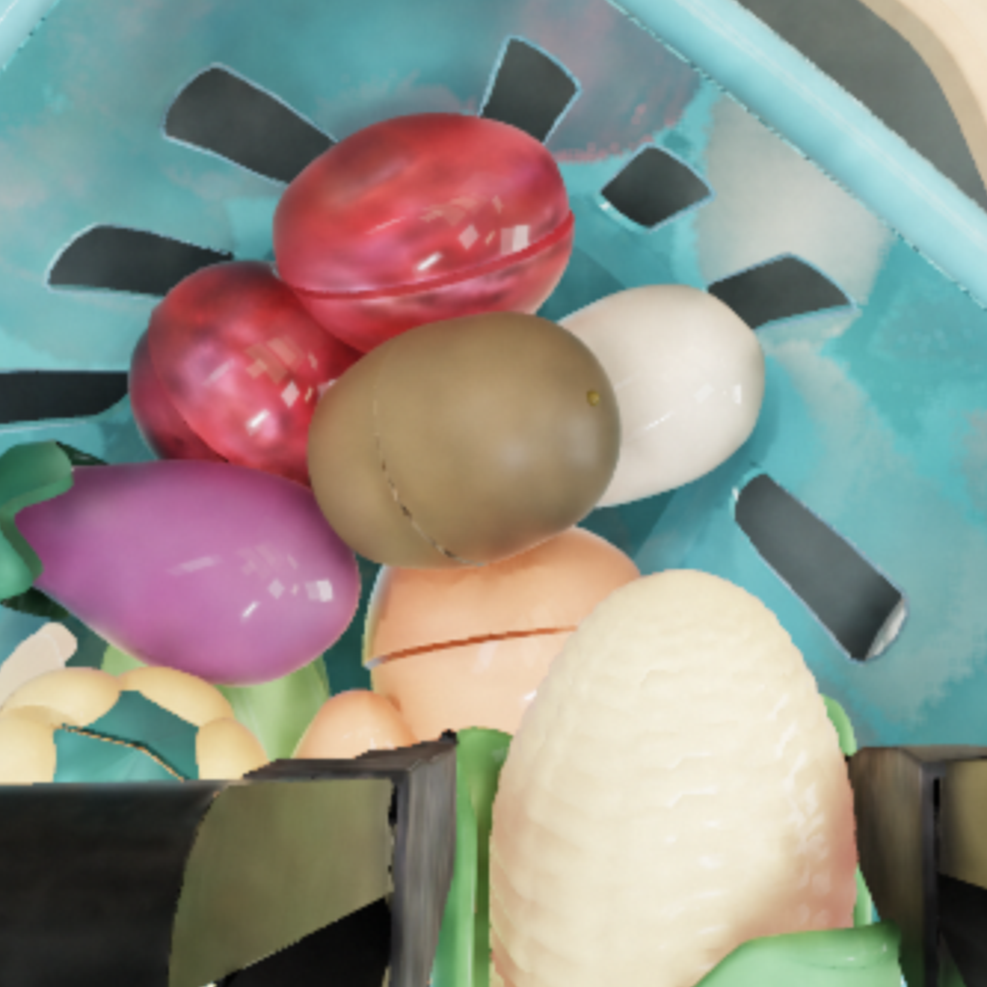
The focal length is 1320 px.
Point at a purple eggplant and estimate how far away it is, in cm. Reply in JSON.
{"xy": [72, 523], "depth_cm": 23.7}
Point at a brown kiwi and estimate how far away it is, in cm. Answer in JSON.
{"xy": [440, 475], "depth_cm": 22.0}
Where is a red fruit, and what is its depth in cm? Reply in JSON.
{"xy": [437, 250], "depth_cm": 23.7}
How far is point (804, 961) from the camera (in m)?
0.111
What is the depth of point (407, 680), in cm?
24.9
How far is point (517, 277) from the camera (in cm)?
24.6
